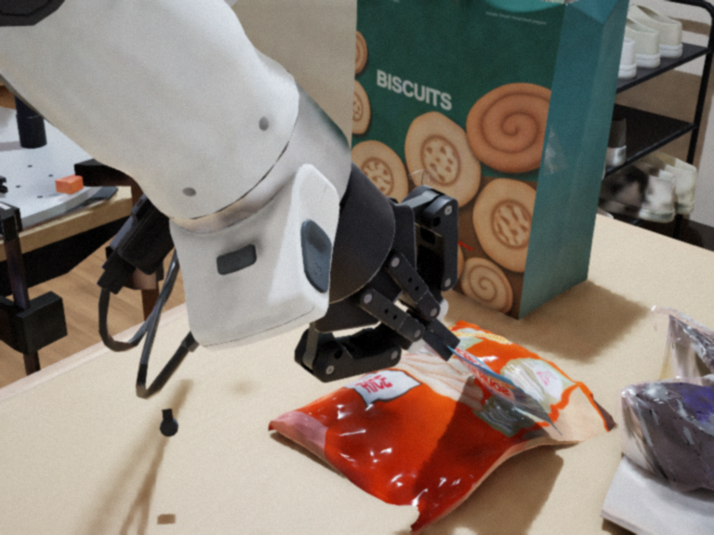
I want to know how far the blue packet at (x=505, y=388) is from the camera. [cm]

62.9

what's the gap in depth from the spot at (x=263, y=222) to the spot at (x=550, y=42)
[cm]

30.4

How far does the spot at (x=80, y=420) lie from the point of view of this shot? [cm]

72.1

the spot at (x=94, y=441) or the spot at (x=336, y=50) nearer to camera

spot at (x=94, y=441)

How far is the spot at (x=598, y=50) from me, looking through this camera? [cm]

77.6

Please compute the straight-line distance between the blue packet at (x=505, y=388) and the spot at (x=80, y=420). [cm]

31.0

